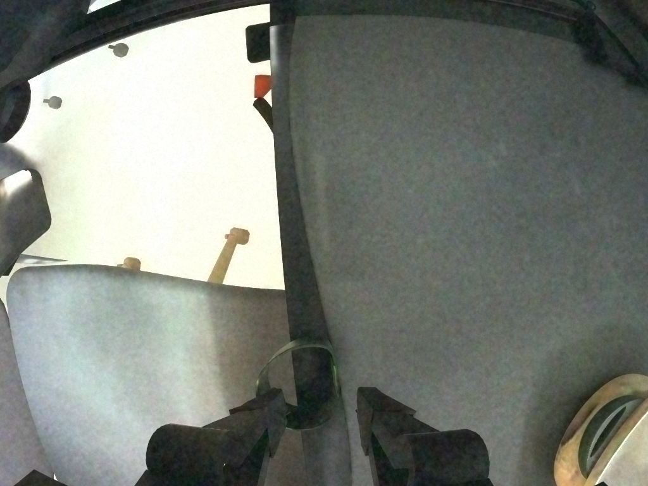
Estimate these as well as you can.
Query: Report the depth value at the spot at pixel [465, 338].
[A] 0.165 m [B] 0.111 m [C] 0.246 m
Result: A
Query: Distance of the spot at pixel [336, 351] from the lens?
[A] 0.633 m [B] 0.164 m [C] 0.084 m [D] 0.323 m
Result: B
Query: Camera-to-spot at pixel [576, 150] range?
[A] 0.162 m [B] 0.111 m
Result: A
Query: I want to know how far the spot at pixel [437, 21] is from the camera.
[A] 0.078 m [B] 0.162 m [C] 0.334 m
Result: B
